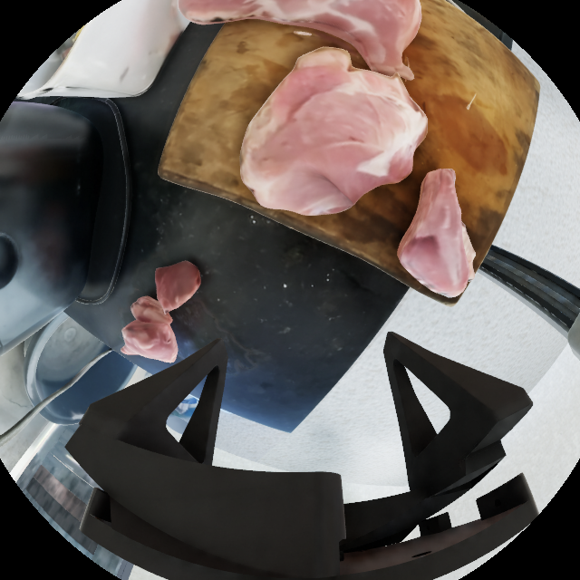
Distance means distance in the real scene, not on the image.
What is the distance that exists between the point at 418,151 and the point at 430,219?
0.059 meters

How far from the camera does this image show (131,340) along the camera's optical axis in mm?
193

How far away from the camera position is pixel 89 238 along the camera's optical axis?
0.640 feet

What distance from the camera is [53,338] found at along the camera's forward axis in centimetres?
37.8

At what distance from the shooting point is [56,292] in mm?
165

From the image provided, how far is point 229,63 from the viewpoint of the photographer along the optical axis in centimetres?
11.2

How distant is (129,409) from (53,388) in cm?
78.7

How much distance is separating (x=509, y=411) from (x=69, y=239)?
1.056ft

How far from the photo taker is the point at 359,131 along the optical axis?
0.354 ft

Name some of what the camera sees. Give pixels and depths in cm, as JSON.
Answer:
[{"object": "long thin cable", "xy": [57, 391], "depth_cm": 14.6}, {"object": "pink pork slab", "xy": [337, 141], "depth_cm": 11.1}]

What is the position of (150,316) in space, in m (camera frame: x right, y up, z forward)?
(-0.149, -0.029, 0.216)

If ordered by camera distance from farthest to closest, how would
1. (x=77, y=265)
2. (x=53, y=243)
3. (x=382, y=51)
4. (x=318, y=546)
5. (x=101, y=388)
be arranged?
(x=101, y=388), (x=77, y=265), (x=53, y=243), (x=382, y=51), (x=318, y=546)

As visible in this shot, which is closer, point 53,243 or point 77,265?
point 53,243

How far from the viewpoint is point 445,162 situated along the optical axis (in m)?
0.130

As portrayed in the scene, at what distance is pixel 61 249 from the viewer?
151 millimetres

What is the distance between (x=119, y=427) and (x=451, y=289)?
18.6cm

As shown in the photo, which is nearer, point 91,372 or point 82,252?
point 82,252

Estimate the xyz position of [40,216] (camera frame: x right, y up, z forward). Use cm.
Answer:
(-21.7, 6.4, 10.8)
